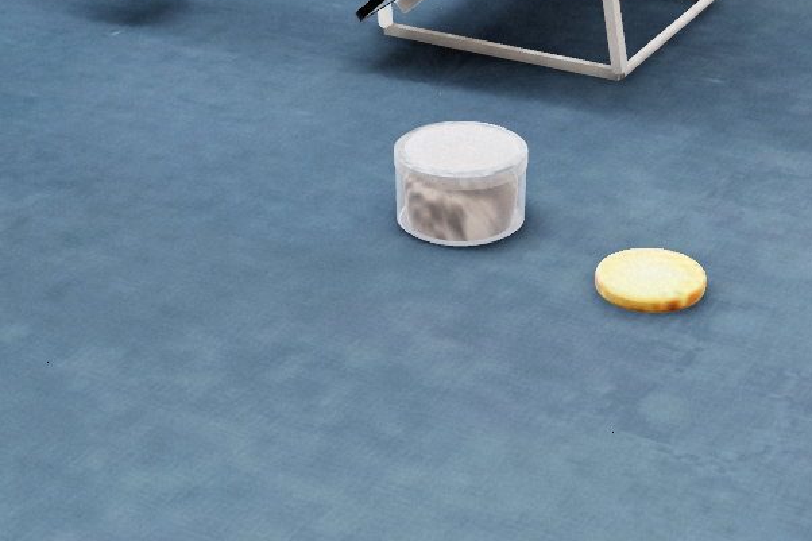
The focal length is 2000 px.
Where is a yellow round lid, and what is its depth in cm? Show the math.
Position in the image: (637, 269)
Edges: (595, 280), (705, 280)
Size in pixels = 705 − 595 = 110 px
True size ≈ 4.8 cm
Depth = focal length × true size ÷ size in pixels = 2000 × 4.8 ÷ 110 = 87.3 cm
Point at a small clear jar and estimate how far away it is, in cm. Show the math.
Position in the image: (451, 216)
Edges: (396, 206), (524, 208)
Size in pixels = √((524 − 396)² + (208 − 206)²) = 128 px
True size ≈ 5.9 cm
Depth = focal length × true size ÷ size in pixels = 2000 × 5.9 ÷ 128 = 92.2 cm
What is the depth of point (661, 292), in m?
0.855
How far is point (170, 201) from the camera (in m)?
0.946
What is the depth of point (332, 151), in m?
1.001
